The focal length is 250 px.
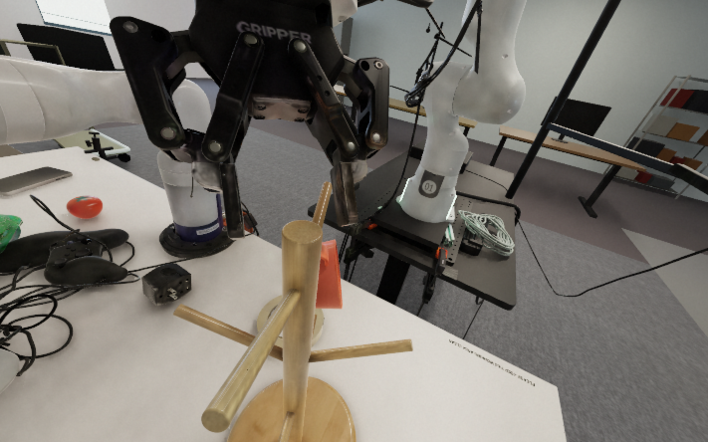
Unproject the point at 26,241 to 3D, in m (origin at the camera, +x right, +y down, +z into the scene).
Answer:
(-0.616, 0.040, 0.498)

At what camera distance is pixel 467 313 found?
1504 mm

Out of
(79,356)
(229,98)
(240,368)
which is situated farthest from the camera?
(79,356)

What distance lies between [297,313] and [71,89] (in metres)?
0.42

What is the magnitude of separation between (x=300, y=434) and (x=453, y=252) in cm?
53.9

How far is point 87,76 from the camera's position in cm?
36.9

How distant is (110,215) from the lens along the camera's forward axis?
66.2 cm

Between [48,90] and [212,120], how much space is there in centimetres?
35.1

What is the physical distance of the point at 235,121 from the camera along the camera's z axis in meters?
0.13

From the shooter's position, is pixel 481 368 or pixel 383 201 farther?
pixel 383 201

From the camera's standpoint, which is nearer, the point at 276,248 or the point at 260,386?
the point at 260,386

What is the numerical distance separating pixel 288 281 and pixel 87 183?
96.5 centimetres

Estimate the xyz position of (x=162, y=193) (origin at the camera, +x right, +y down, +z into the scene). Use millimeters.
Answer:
(-568, -80, 779)

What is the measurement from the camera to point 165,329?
0.44m

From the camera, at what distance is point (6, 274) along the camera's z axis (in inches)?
18.65

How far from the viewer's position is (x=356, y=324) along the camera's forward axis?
496 mm

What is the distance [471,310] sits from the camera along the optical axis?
152.8 centimetres

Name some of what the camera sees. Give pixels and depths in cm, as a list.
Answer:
- travel adapter (155, 282): 45.3 cm
- red tomato (86, 205): 61.3 cm
- smartphone (17, 184): 69.5 cm
- black game controller (74, 260): 46.3 cm
